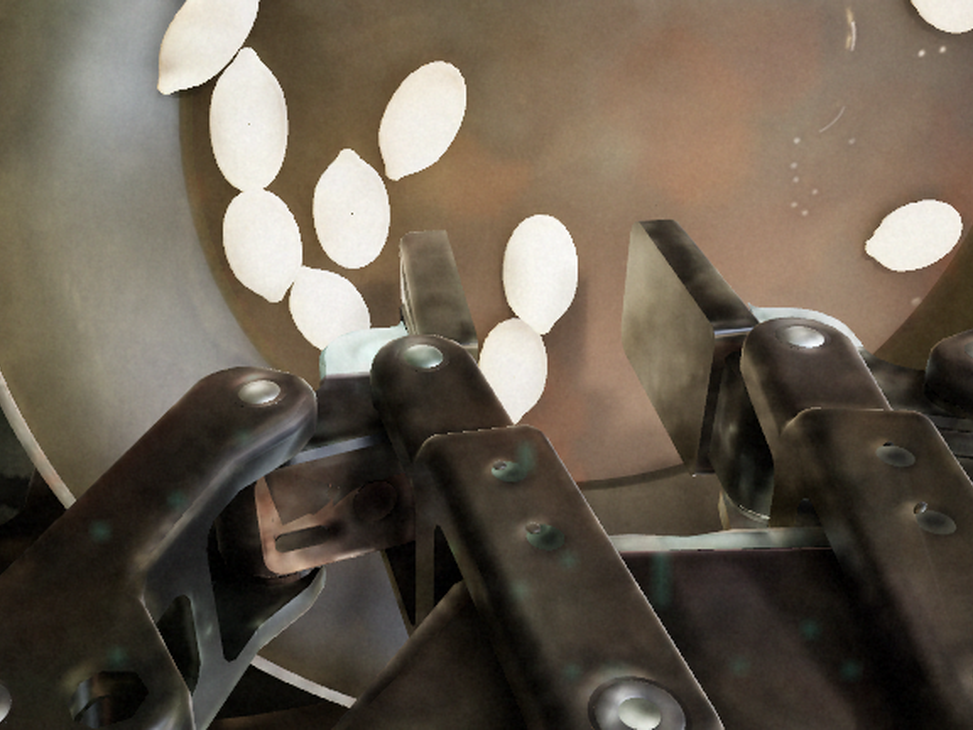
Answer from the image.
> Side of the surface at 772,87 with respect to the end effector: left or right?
The surface at 772,87? right.
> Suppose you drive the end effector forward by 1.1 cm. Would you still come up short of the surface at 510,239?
Yes.
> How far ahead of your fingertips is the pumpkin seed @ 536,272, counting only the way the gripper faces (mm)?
The pumpkin seed @ 536,272 is 23 mm ahead.
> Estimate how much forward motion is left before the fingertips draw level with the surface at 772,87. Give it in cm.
2.7 cm from the fingertips.
